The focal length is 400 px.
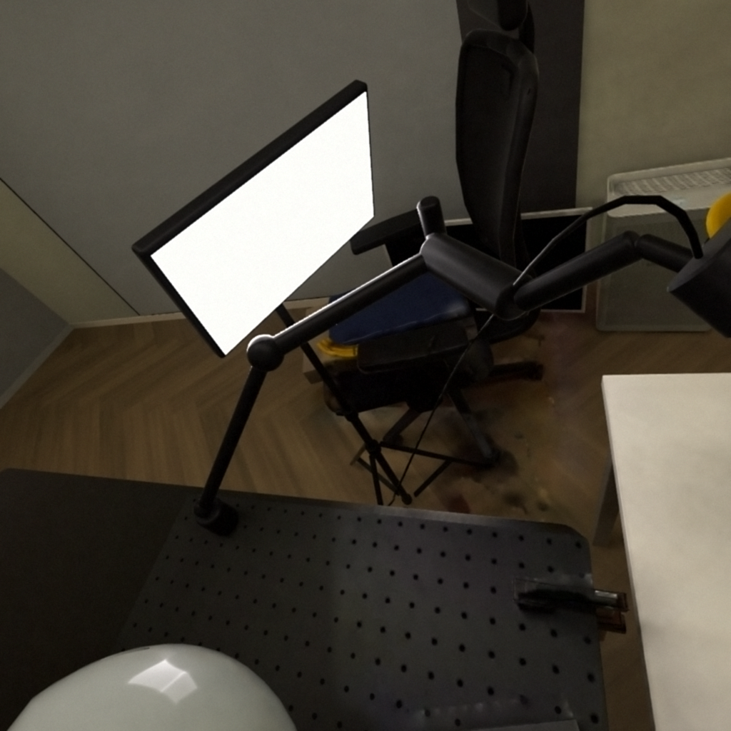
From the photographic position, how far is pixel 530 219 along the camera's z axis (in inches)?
50.12

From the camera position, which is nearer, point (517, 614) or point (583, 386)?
point (517, 614)

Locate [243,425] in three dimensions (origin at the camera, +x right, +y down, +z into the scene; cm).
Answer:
(-15.1, 7.4, 49.8)

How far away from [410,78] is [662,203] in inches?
57.41

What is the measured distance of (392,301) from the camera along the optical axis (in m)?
1.219

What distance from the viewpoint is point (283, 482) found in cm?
162.1

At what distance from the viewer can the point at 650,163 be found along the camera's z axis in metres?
1.350

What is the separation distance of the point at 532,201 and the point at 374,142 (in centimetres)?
63.9

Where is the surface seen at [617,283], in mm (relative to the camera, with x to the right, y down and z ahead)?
(859, -281, 1373)

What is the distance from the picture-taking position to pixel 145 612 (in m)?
0.575

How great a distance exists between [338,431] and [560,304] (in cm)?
99.6

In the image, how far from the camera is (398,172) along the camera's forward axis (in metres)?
1.573

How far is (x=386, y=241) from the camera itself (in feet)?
4.261

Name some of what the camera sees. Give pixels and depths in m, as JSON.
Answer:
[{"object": "black chair", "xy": [497, 60], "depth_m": 0.828}, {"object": "light stand tripod", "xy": [355, 420], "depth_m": 0.979}]

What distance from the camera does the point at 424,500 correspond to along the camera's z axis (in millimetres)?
1380

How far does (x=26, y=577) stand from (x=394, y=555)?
0.670 metres

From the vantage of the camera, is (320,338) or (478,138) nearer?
(478,138)

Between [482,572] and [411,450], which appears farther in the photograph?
[411,450]
